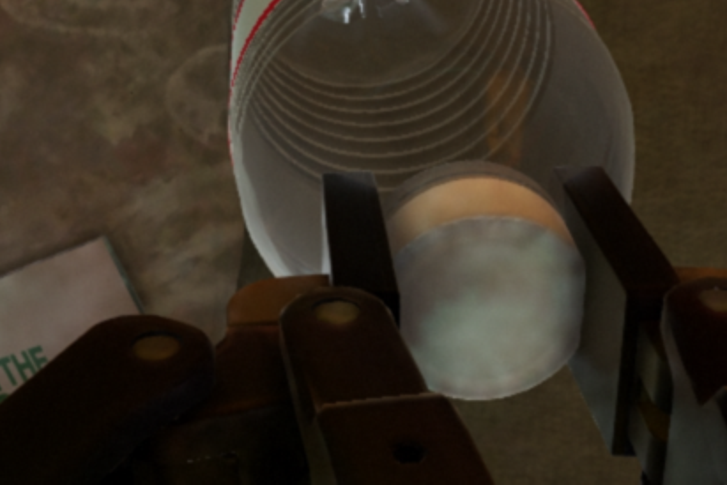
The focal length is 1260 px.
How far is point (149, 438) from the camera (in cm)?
12.0
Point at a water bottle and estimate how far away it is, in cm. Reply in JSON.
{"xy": [381, 71], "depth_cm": 16.9}
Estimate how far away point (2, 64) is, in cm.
53.5
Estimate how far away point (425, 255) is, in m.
0.150
